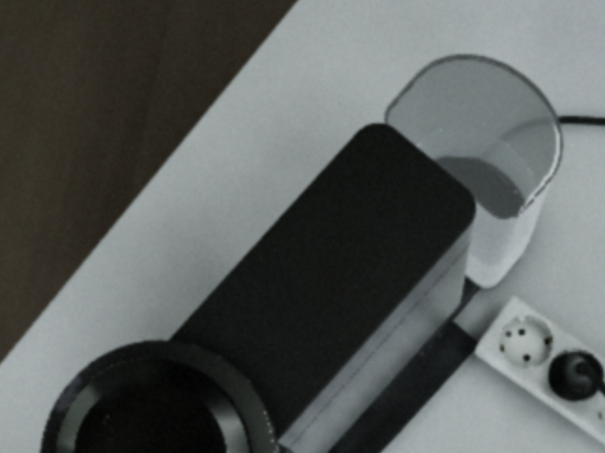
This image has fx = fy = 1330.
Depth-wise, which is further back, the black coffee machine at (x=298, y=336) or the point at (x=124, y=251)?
the point at (x=124, y=251)
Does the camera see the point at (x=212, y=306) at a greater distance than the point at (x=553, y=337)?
no
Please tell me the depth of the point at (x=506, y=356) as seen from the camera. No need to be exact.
around 38 inches
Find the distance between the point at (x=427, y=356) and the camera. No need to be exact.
around 39 inches
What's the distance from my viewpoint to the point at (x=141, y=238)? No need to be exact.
around 41 inches
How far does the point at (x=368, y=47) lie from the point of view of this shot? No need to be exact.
around 42 inches
